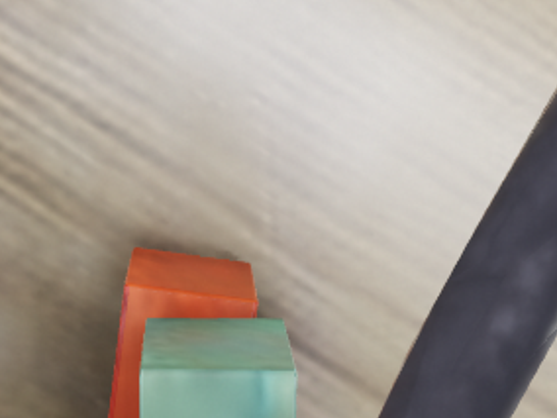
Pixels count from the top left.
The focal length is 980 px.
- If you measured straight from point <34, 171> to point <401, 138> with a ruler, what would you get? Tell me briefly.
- Just about 0.089 m.
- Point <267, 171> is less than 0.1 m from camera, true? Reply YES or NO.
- NO
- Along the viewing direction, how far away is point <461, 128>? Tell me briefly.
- 0.241 m, roughly.
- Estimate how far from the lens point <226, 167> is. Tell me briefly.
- It's roughly 0.238 m from the lens.
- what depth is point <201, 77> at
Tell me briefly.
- Estimated at 0.233 m.
